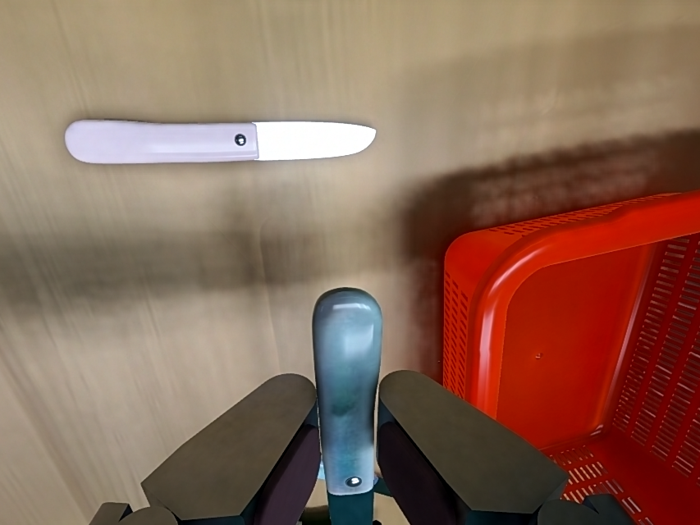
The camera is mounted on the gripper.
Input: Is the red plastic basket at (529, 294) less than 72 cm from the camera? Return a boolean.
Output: True
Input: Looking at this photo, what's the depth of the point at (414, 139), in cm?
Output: The depth is 21.9 cm.
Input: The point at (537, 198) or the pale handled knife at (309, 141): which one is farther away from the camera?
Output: Probably the point at (537, 198).
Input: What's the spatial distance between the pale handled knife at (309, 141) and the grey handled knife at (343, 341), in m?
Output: The distance is about 0.141 m.
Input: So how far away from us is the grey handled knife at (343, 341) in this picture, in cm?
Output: 10.0 cm.
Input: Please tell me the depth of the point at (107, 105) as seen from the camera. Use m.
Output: Roughly 0.170 m.
